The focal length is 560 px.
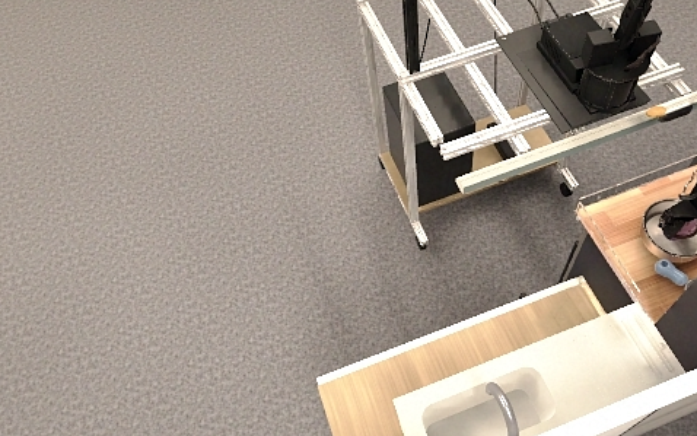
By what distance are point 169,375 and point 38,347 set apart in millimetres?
381

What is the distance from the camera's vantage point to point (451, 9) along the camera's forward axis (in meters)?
2.03

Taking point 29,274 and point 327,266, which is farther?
point 29,274

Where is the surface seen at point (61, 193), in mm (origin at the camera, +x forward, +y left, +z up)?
(1804, 880, 74)

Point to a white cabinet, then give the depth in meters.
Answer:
(331, 376), 0.878 meters

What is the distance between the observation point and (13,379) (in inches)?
58.53

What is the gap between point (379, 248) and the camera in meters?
1.54

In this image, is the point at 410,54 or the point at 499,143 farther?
the point at 499,143

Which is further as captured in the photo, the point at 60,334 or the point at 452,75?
the point at 452,75

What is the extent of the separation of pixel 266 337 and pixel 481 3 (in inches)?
37.00

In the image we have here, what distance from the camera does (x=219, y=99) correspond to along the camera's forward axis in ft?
6.34

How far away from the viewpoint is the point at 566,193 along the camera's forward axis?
1522 millimetres

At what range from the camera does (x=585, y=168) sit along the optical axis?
5.214 feet

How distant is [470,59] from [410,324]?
2.218 feet

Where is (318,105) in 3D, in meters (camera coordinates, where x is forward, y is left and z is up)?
(1.860, 0.095, 0.366)

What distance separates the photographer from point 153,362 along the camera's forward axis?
1.46 meters

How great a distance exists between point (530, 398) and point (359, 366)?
0.27 metres

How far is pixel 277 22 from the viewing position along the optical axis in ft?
6.92
